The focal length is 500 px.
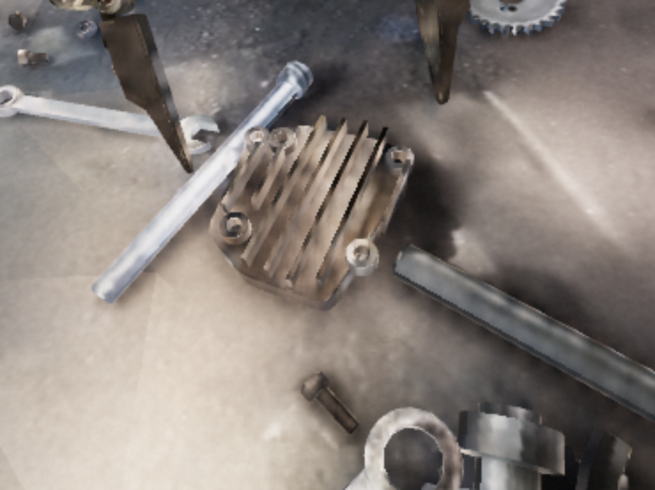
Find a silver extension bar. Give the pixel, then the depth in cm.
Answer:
(137, 255), 21.5 cm

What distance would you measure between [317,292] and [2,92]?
0.761 ft

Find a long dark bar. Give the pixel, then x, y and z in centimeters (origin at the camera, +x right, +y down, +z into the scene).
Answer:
(436, 275), at (4.2, 1.0, 19.9)

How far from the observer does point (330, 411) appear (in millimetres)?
189

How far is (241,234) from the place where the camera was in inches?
8.10

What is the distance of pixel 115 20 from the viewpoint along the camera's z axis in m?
0.150

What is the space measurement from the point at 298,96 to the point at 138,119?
88 millimetres

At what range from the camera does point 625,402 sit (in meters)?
0.181

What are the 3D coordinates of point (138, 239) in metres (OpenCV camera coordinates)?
(-0.084, -0.004, 0.218)

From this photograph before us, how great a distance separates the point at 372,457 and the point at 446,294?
69 mm

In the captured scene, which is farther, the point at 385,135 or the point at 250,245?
the point at 385,135

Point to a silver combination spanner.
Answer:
[32,108]

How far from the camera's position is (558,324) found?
0.189 meters

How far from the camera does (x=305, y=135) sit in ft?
0.770

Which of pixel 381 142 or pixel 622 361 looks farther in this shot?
pixel 381 142

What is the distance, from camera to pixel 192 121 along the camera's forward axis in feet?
0.839

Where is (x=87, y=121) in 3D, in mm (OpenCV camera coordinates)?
(-134, -70, 261)

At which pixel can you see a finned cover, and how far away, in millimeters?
(326, 216), 212 millimeters

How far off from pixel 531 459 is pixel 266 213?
123 mm

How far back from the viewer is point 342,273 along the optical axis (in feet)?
0.663

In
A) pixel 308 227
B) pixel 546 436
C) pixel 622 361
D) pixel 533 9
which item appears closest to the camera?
pixel 546 436
